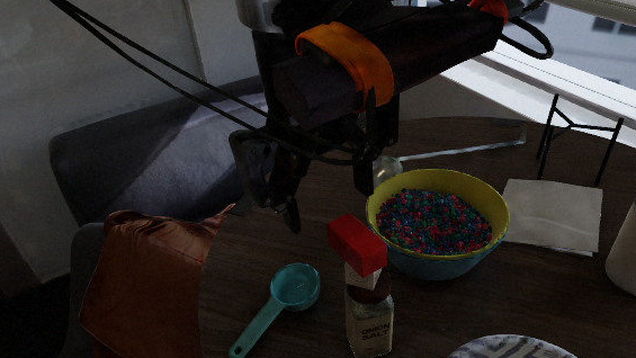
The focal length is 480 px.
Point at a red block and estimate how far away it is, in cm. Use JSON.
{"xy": [351, 236], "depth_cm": 44.7}
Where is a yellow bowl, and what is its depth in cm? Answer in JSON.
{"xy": [454, 184], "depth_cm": 66.3}
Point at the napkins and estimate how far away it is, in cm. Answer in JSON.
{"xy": [571, 223], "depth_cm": 65.2}
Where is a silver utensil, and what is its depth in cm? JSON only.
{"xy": [393, 167], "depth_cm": 72.7}
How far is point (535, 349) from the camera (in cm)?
40.8
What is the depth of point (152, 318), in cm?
105.2
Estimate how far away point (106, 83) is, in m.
1.800
